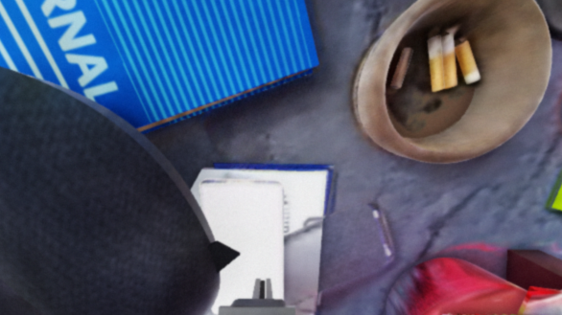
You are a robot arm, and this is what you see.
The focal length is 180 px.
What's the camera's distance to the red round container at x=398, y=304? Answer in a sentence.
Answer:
The red round container at x=398, y=304 appears at a camera distance of 19 cm.
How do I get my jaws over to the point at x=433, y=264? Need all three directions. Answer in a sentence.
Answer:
The hand-frame displacement from the fingertips to the point at x=433, y=264 is 18 cm right, 0 cm up and 3 cm forward.
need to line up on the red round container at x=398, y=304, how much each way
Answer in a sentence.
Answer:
The sideways and vertical offset from the gripper's axis to the red round container at x=398, y=304 is 14 cm right and 4 cm down.
